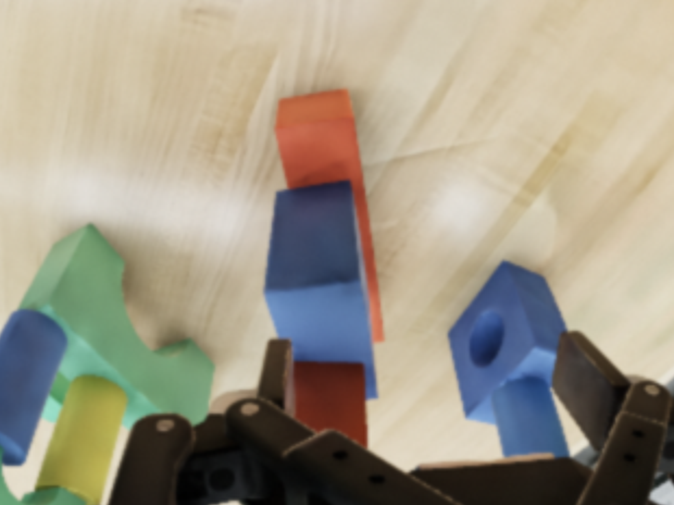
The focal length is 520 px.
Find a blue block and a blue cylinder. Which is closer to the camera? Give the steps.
Blue block: at (305, 292), depth ≈ 19.2 cm
Blue cylinder: at (22, 399), depth ≈ 22.1 cm
Compare the depths: 19.2 < 22.1
Answer: blue block
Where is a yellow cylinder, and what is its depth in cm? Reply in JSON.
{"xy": [85, 414], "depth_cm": 27.0}
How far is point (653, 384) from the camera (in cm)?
11.2
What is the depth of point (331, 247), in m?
0.205
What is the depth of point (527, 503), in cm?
8.4
